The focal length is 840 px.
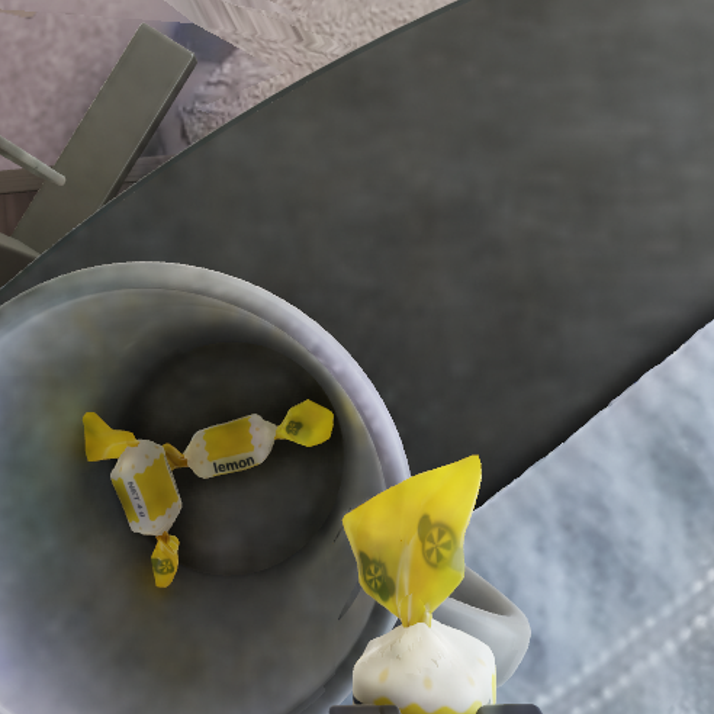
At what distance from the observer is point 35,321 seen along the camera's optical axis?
14.2 centimetres

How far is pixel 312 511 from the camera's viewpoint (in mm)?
237

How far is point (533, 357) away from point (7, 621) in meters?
0.16

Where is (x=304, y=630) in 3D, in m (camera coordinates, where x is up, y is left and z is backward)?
(-0.059, 0.012, -0.176)

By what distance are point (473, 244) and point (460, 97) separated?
0.140ft

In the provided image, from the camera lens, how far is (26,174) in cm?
98.1

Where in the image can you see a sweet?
(144, 463)

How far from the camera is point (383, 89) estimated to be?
24.8 centimetres

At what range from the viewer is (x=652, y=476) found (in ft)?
0.80

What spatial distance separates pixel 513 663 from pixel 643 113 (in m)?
0.16

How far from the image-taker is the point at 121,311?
0.17 m

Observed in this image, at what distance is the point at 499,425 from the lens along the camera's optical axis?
0.813ft

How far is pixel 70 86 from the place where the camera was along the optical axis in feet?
3.23

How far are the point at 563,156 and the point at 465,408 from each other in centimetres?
7.8

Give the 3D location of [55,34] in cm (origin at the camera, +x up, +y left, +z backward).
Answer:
(38.2, 35.9, -98.5)
